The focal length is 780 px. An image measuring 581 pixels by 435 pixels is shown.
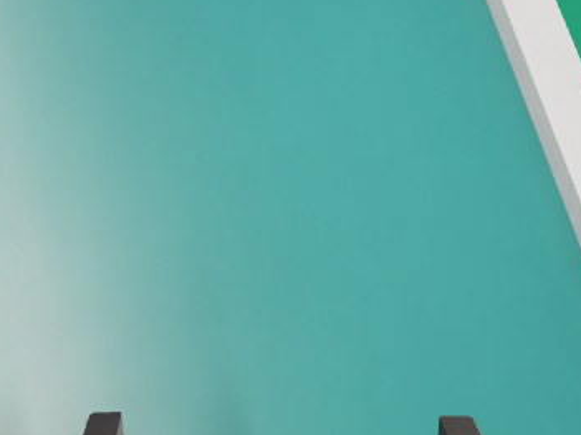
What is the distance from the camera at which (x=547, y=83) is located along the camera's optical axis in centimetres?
39.3

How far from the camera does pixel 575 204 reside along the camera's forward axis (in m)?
0.376

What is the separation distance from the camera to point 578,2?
447 millimetres

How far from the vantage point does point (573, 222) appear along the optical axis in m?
0.378

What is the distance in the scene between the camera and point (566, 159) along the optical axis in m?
0.380

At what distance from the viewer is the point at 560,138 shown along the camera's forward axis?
0.383 meters

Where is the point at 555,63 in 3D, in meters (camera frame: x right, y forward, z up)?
(0.130, 0.402, 0.077)

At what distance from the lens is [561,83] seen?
1.309ft

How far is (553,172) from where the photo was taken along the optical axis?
384 millimetres

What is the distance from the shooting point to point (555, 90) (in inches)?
15.53
